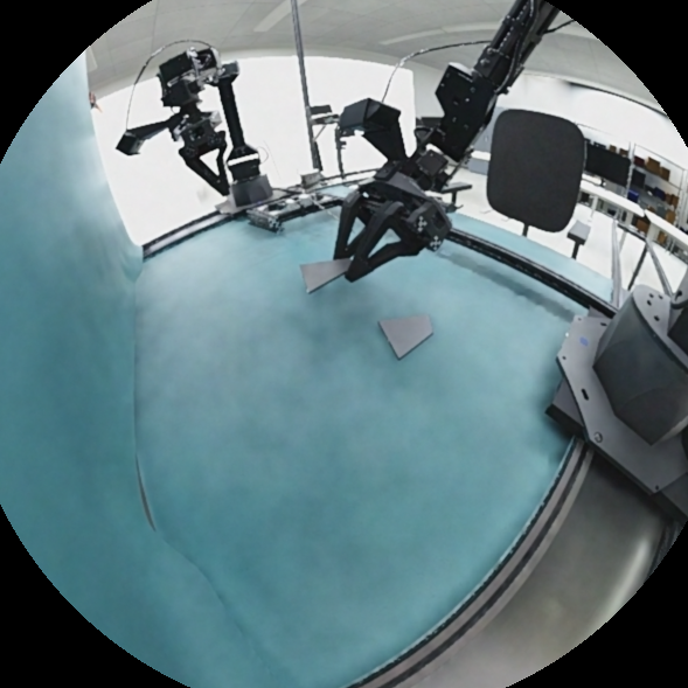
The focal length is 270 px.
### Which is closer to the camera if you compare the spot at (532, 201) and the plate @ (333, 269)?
plate @ (333, 269)

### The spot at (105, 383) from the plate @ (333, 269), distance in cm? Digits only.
28.5

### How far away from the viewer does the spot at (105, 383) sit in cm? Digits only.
20.2

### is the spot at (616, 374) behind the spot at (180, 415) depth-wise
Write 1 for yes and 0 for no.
0

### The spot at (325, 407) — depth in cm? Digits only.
21.9

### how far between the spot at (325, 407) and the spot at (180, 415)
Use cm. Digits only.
14.5

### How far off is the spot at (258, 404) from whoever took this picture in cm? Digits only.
22.5

